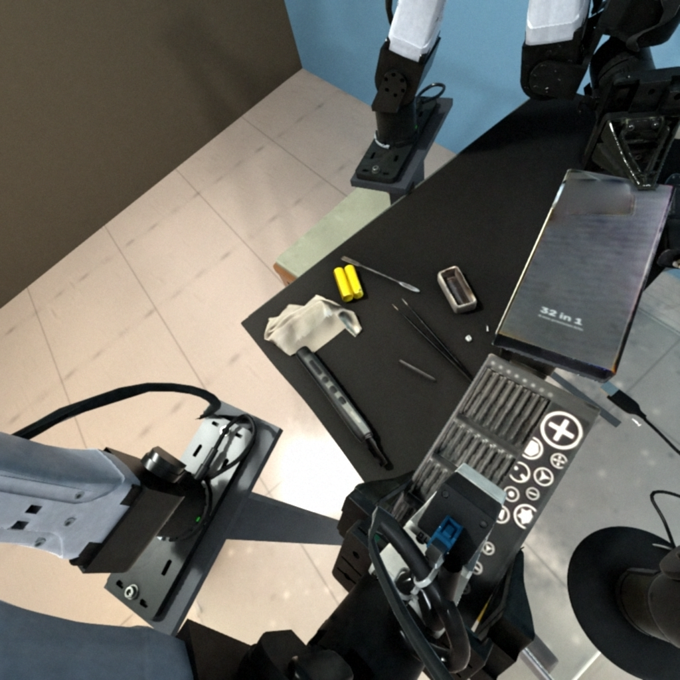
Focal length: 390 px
Estimate the camera's range to the off-white cloth at (x=298, y=327). (Unit: inches) Leave out the unit. Answer: 20.0
distance camera the spot at (x=416, y=560)
(Unit: inches) Leave out the unit. Answer: 7.3
The black usb cable at (x=611, y=390) and the spot at (x=560, y=103): how much farther off is the second one in inches? Leave out the unit. Answer: 8.9
Which has the larger distance to the camera, the grey case sleeve at (x=577, y=303) or the grey electric screwdriver at (x=332, y=389)? Answer: grey electric screwdriver
Let me know whether the spot at (x=610, y=616) is farther from the camera than 9in. Yes or no? Answer: Yes.
10in — is the spot at (x=115, y=654) closer than that to the camera? Yes or no? Answer: Yes.
